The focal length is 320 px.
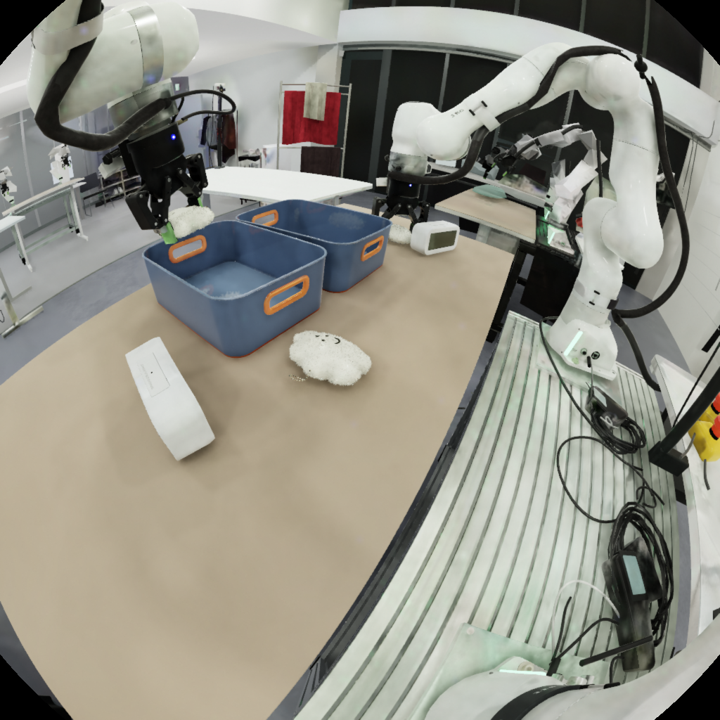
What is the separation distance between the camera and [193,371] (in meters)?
0.37

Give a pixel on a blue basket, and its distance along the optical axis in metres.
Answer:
(226, 305), 0.338 metres

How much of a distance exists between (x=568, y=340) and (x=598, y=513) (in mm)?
410

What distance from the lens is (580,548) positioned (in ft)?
1.16

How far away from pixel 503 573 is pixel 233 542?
1.131 ft

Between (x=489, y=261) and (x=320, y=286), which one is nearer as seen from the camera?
(x=320, y=286)

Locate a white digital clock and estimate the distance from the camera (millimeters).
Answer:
(178, 417), 245 millimeters

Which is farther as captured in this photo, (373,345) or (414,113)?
(414,113)

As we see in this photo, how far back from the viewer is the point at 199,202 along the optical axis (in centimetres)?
40.9

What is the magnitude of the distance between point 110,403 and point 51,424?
0.320ft

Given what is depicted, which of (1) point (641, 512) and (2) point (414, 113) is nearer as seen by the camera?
(1) point (641, 512)

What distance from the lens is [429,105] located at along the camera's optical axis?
0.53m

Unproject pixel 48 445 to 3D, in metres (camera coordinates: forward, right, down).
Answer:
(0.246, -0.377, 0.103)

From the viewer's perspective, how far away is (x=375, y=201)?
69.6 centimetres

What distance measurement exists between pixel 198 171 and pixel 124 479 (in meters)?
0.43

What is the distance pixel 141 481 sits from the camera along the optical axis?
0.25 meters

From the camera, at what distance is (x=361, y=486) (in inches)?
11.21

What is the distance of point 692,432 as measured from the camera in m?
0.34

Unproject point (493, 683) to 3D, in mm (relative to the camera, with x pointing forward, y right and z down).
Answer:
(179, 132, 319)
